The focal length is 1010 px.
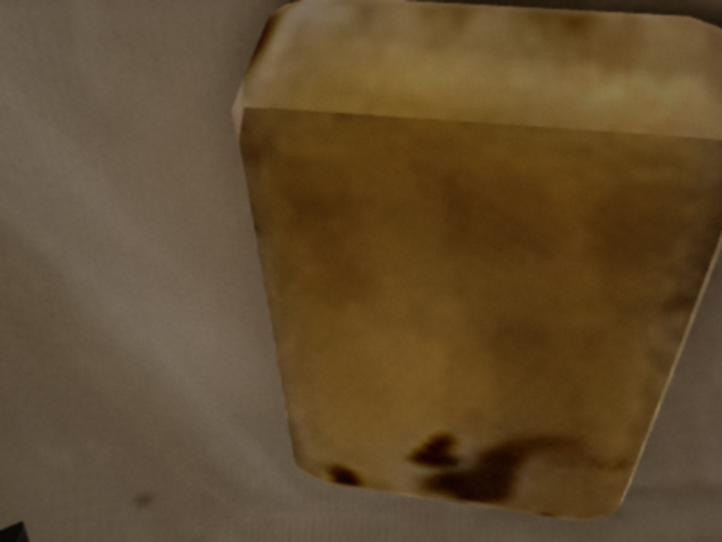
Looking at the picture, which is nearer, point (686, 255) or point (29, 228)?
point (686, 255)

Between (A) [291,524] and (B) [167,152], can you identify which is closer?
(B) [167,152]

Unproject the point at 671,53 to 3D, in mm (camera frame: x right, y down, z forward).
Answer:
(33, -23, 105)

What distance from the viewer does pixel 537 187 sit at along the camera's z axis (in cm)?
10.4

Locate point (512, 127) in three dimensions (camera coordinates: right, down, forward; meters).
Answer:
(0.015, -0.015, 0.101)

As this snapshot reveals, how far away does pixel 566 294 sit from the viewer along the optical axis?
115mm

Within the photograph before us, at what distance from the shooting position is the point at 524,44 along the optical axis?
0.107 meters

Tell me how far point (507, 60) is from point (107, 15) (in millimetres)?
59

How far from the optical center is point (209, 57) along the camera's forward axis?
0.137 m

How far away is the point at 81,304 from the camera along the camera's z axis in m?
0.183

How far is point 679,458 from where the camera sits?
0.185 meters

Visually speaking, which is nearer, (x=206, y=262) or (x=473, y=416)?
(x=473, y=416)

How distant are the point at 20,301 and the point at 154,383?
0.030m

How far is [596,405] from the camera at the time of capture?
128 millimetres

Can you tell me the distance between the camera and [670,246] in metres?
0.106

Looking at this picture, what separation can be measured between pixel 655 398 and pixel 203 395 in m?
0.098

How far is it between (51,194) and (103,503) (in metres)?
0.079
